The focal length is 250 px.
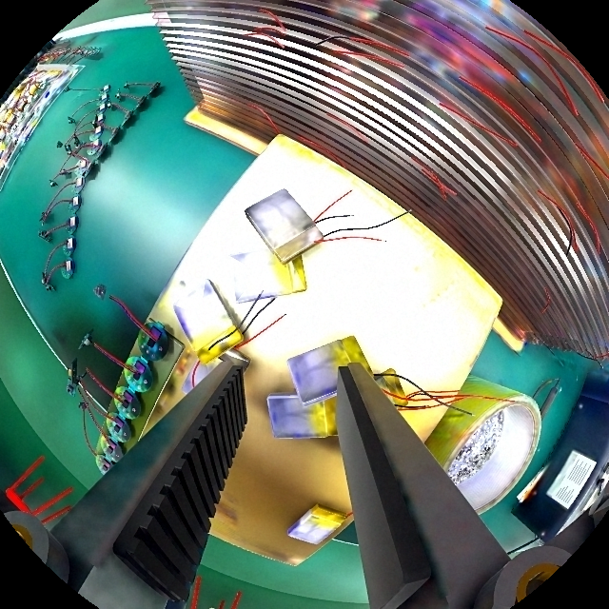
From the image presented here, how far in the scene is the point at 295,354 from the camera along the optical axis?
4.02 inches

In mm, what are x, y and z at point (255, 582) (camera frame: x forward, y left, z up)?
(859, 306, -1737)

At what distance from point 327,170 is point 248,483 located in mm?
153

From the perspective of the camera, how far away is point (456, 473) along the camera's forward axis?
0.119 meters

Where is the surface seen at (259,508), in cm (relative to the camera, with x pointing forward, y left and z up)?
(10.0, 2.4, -10.6)

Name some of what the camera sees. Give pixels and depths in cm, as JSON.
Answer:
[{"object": "silver battery", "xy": [295, 230], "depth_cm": 9.2}]

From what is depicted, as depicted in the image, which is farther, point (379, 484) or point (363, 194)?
point (363, 194)

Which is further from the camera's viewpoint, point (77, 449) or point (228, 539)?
point (77, 449)

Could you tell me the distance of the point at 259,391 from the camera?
10.1 centimetres

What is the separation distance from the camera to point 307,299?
103 millimetres

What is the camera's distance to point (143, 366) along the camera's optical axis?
3.59 inches

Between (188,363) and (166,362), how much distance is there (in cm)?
1.0

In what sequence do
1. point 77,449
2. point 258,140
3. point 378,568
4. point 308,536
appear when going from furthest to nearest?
1. point 77,449
2. point 258,140
3. point 308,536
4. point 378,568

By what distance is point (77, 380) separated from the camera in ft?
0.332

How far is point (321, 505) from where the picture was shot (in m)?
0.099

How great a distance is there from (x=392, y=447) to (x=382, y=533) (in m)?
0.015

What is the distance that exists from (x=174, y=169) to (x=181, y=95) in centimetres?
8.1

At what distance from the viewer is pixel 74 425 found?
827mm
